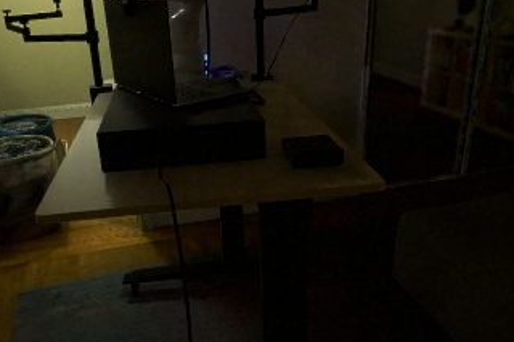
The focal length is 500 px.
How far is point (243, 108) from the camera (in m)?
1.17
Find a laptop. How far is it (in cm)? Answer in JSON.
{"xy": [137, 52], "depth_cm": 122.6}
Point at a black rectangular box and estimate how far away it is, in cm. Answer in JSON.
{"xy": [201, 130], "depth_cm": 106.1}
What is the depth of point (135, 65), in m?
1.25
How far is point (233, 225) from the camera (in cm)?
220.9
